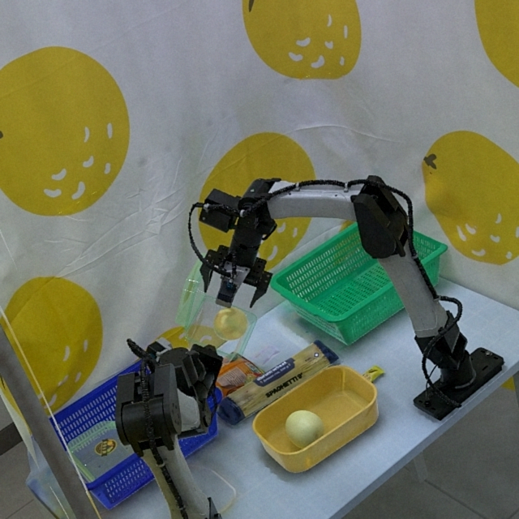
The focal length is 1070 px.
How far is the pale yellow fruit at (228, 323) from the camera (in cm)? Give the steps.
Real size ~ 7.2 cm
Edge pixels: (213, 323), (247, 323)
Size in pixels = 247 - 213 = 34 px
Depth = focal length * real size / size in pixels = 1070 * 7.2 / 34 = 226.6 cm
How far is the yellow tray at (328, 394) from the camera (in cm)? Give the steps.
Real size ~ 24.8 cm
Edge pixels: (267, 451), (370, 381)
Size in pixels = sqrt((370 - 267)**2 + (451 - 381)**2) = 125 px
Depth = focal length * real size / size in pixels = 1070 * 24.8 / 125 = 212.3 cm
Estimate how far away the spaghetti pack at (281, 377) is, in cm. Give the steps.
Real size ~ 27.5 cm
Edge pixels: (220, 417), (329, 348)
Size in pixels = sqrt((329 - 220)**2 + (417 - 348)**2) = 129 px
Depth = focal length * real size / size in pixels = 1070 * 27.5 / 129 = 228.1 cm
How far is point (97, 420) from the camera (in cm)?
228.3
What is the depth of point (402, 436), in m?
2.072
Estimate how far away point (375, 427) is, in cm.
211.3
